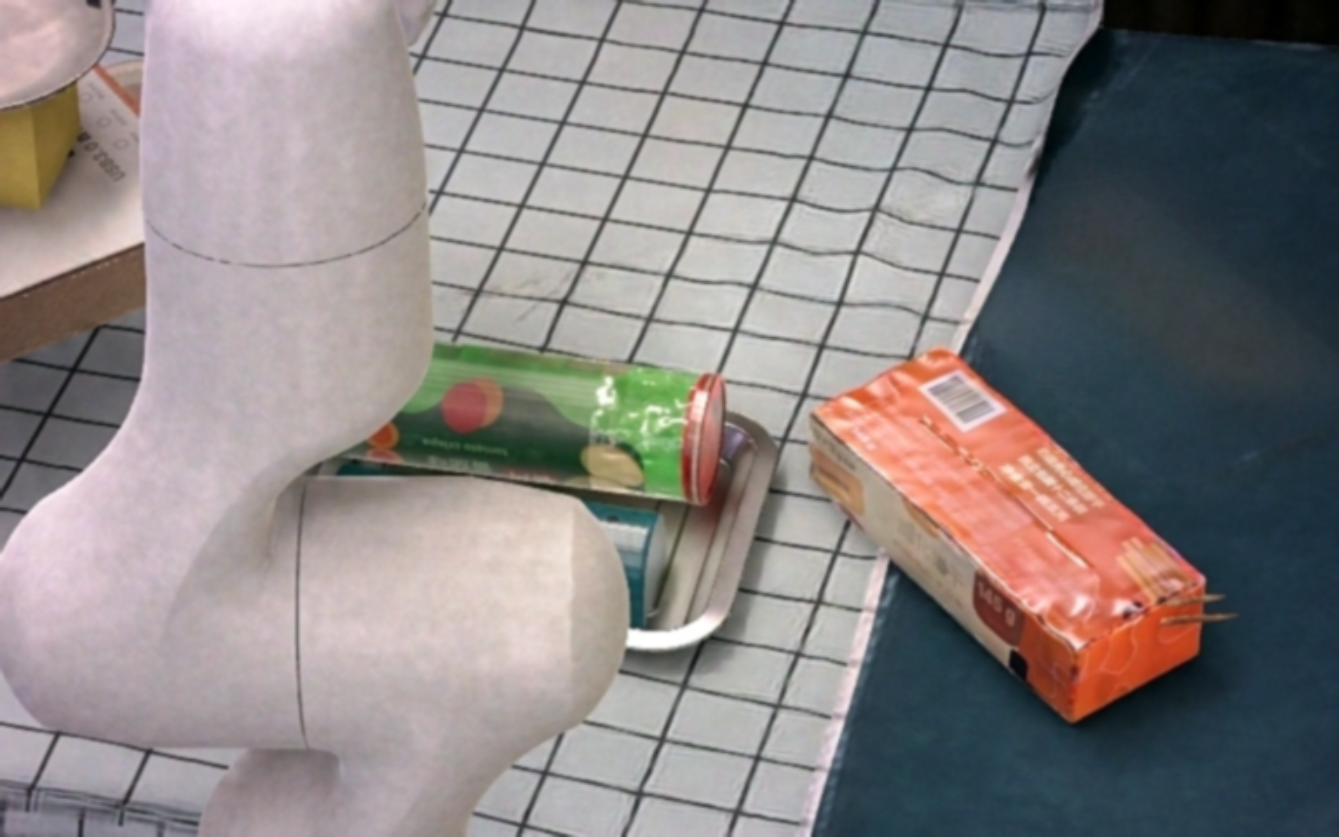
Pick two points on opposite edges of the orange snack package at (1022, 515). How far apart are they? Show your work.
Actual span ~ 9.7 cm
Opposite edges: (941, 605), (1073, 459)
Span in pixels = sqrt((1073 - 941)**2 + (605 - 459)**2) = 197 px
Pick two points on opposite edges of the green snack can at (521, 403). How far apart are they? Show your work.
Actual span ~ 6.4 cm
Opposite edges: (511, 479), (528, 352)
Span in pixels = sqrt((528 - 511)**2 + (479 - 352)**2) = 128 px
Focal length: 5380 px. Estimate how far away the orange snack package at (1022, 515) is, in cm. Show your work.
Distance = focal length * actual span / span in pixels = 5380 * 9.7 / 197 = 264.9 cm
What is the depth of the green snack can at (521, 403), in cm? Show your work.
Distance = focal length * actual span / span in pixels = 5380 * 6.4 / 128 = 269.0 cm
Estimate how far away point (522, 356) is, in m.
2.714
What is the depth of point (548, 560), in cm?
213.1
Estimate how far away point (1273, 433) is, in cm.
276.2
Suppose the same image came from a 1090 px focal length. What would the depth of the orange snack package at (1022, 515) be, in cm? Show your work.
Distance = focal length * actual span / span in pixels = 1090 * 9.7 / 197 = 53.7 cm
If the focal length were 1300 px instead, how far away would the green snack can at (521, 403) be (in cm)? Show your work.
Distance = focal length * actual span / span in pixels = 1300 * 6.4 / 128 = 65.0 cm
